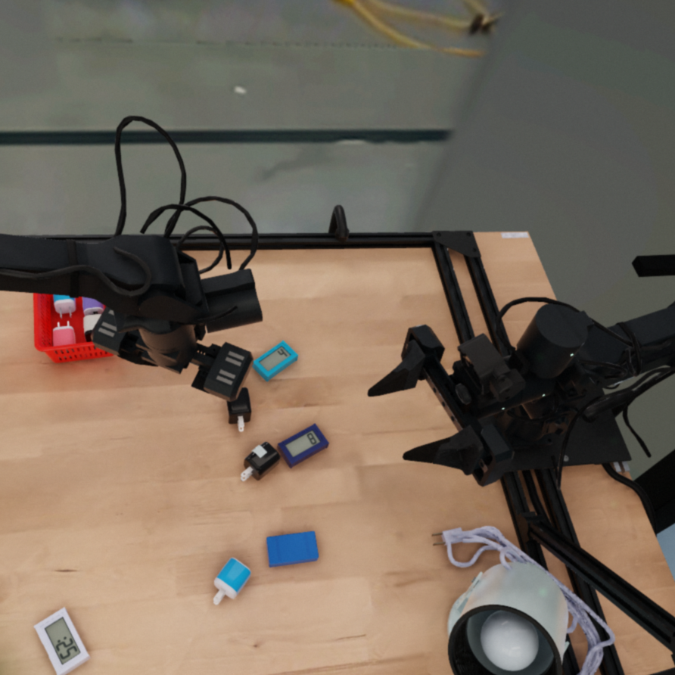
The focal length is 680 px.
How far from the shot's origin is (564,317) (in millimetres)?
716

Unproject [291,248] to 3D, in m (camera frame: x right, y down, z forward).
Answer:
(-0.075, -0.146, 1.121)

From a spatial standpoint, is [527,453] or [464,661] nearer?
[464,661]

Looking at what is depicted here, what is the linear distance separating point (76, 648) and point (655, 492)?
855mm

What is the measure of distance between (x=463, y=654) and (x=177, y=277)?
481mm

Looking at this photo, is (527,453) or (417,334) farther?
(527,453)

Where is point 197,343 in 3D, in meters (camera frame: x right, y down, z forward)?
(-0.169, 0.008, 0.820)

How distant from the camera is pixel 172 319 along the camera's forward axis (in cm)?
67.3

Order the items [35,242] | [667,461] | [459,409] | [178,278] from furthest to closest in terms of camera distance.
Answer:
[667,461], [459,409], [178,278], [35,242]

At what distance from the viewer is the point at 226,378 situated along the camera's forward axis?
2.609ft

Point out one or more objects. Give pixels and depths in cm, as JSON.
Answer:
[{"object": "white lamp", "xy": [503, 651], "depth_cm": 68.0}, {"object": "black charger plug", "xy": [262, 460], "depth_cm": 87.4}, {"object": "blue charger plug", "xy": [228, 578], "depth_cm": 78.8}, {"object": "blue rectangular box", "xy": [278, 549], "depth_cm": 83.2}]

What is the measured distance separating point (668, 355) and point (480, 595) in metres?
0.420

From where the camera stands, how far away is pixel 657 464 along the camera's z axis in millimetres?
1088

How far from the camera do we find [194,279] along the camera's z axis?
0.697 m

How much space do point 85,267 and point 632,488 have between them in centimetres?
78.1

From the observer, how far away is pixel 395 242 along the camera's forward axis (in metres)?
1.148

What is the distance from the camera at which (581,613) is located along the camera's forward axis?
806 millimetres

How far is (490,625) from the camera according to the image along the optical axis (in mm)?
696
